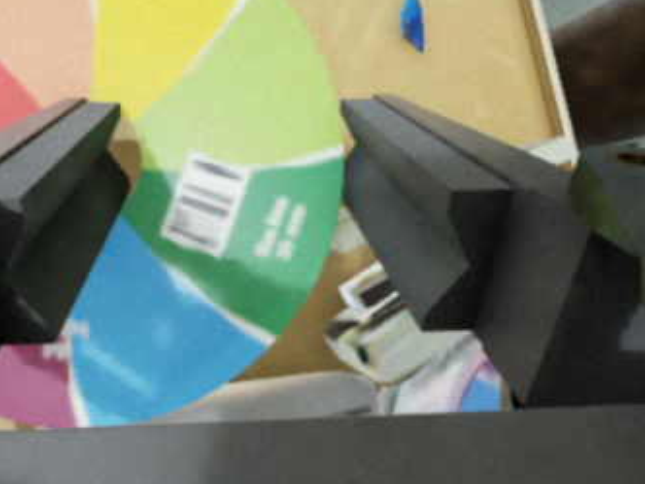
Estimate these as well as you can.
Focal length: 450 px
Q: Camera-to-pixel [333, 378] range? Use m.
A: 0.160
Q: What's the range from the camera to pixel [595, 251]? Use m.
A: 0.048
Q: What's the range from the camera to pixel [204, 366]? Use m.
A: 0.096
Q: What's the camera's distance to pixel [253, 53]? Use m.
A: 0.098
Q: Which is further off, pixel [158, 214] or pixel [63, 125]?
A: pixel [158, 214]
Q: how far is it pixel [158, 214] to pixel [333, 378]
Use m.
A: 0.093
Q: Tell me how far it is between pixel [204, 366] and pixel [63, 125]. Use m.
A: 0.057
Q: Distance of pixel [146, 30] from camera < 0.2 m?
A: yes
